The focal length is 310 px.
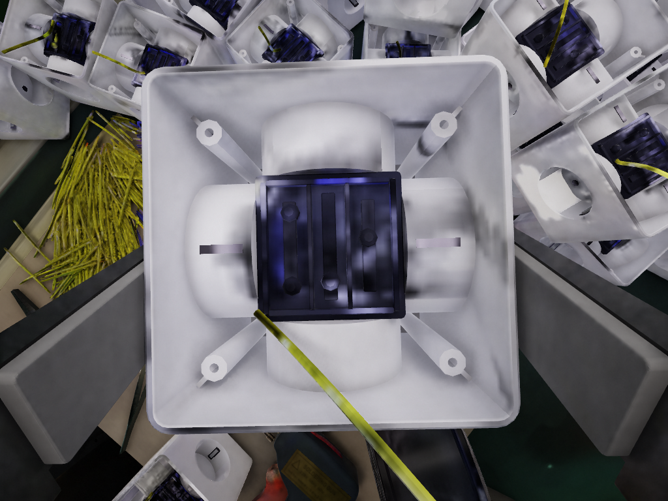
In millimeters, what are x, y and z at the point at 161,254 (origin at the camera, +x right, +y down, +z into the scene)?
(-37, 1, 66)

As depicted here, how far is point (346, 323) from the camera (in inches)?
2.98

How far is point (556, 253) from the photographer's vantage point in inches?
2.46

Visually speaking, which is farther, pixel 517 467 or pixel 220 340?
pixel 517 467

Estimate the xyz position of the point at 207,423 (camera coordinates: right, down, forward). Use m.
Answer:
(-0.026, 0.035, 0.063)

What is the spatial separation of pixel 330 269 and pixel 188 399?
1.81 inches

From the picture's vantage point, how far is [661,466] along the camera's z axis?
0.038 meters

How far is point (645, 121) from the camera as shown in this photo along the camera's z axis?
0.183 meters

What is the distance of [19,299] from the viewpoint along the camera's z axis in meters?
0.315

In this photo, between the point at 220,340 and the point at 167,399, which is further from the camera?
the point at 220,340

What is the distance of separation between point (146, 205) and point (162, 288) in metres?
0.018

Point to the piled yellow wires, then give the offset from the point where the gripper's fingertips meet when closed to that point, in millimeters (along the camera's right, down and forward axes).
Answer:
[89, 208], offset (-250, -46, 228)

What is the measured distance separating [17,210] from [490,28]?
45.9 centimetres

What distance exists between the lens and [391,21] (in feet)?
0.779

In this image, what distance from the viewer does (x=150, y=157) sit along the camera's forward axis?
6.3 centimetres

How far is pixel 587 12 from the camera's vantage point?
0.181m

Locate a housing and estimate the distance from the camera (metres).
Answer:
(365, 273), 0.079 metres

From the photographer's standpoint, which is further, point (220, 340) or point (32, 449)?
point (220, 340)
